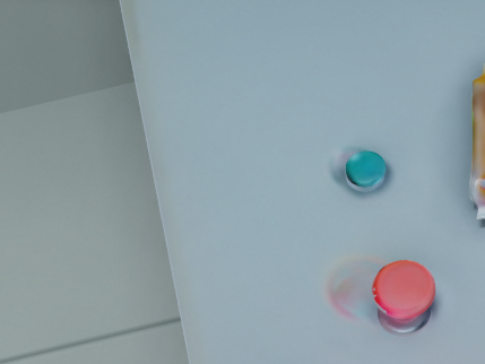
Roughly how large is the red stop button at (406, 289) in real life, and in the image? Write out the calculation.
Physical span ≈ 3.8 cm
Endpoints: (372, 289), (435, 289)
Span in pixels = 435 − 372 = 63 px
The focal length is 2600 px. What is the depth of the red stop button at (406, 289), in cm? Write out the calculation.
Depth = focal length × physical span ÷ span in pixels = 2600 × 3.8 ÷ 63 = 156.8 cm
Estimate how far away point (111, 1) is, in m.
2.683
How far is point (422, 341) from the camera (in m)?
1.566
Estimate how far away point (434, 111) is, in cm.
164.9
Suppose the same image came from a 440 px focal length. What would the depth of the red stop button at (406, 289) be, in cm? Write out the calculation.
Depth = focal length × physical span ÷ span in pixels = 440 × 3.8 ÷ 63 = 26.5 cm
